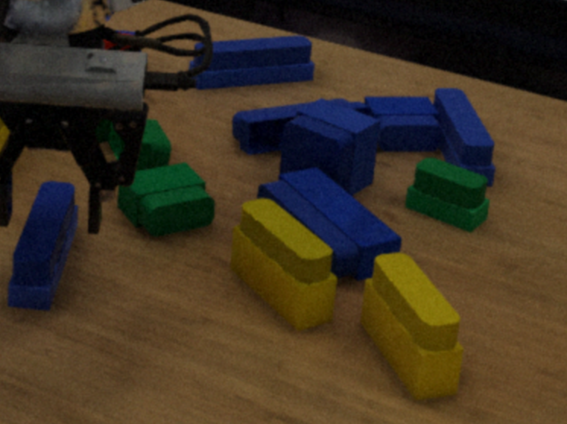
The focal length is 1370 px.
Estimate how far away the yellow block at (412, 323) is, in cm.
95.8
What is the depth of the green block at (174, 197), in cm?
118.3
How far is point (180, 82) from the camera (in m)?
0.882
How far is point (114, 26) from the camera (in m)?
1.528
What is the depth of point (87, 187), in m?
1.182
